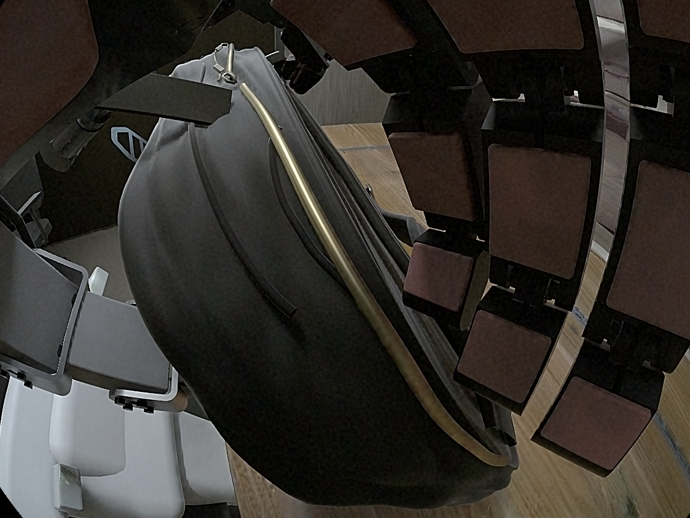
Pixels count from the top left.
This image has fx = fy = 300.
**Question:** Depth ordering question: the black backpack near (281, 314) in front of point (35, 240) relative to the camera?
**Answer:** Yes

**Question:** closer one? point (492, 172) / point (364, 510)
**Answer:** Point (492, 172)

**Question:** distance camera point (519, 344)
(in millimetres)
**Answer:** 67 mm

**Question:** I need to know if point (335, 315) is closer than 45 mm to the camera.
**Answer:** No

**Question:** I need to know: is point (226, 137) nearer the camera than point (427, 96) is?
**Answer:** No

